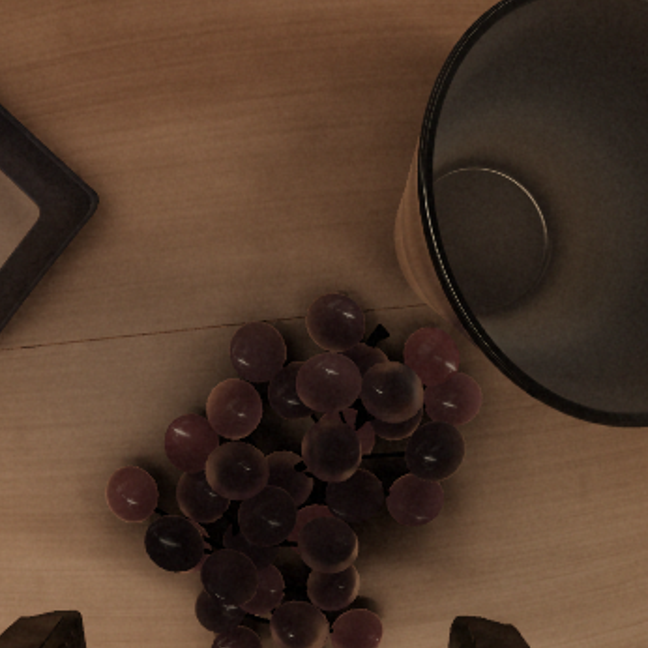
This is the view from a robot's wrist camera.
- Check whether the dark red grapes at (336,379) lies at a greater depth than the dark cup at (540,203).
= No
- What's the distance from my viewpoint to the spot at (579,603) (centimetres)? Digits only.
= 19.6
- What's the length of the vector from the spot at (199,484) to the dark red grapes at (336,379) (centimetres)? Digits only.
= 5.2
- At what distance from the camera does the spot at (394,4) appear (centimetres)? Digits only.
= 18.0
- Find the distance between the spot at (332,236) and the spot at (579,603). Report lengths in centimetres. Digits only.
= 15.5
